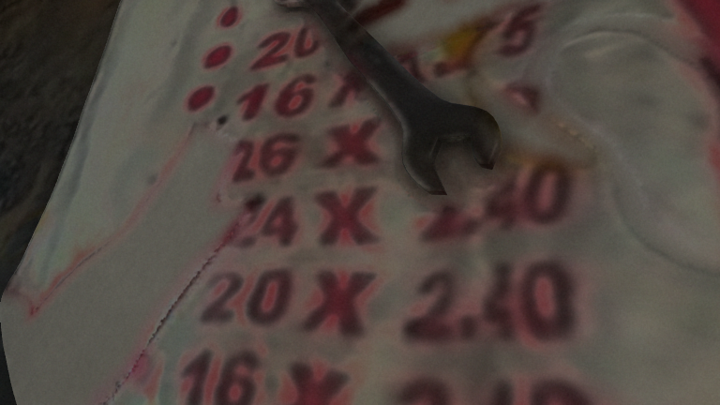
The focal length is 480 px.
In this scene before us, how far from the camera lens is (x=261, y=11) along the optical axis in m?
0.189

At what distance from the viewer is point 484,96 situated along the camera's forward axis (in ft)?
0.402

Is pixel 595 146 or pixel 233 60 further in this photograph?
pixel 233 60

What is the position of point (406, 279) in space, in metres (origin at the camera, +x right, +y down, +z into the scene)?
(0.011, 0.018, 0.114)

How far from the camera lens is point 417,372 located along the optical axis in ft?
0.341

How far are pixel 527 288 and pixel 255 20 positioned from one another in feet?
0.481

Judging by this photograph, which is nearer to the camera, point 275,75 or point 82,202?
point 275,75

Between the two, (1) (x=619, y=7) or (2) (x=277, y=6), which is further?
(2) (x=277, y=6)

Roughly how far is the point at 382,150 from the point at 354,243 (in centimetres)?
2.7

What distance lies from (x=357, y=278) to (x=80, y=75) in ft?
0.737

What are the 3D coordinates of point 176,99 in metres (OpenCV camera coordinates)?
(-0.074, -0.041, 0.194)

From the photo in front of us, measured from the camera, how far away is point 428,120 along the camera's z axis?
0.398 ft

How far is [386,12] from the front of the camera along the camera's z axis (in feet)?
0.501

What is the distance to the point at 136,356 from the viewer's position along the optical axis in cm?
14.9

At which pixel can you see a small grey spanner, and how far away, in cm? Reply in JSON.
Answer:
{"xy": [447, 124], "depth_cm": 11.8}

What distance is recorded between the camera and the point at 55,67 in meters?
0.284

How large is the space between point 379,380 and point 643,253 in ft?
0.196

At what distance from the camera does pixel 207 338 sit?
0.454 feet
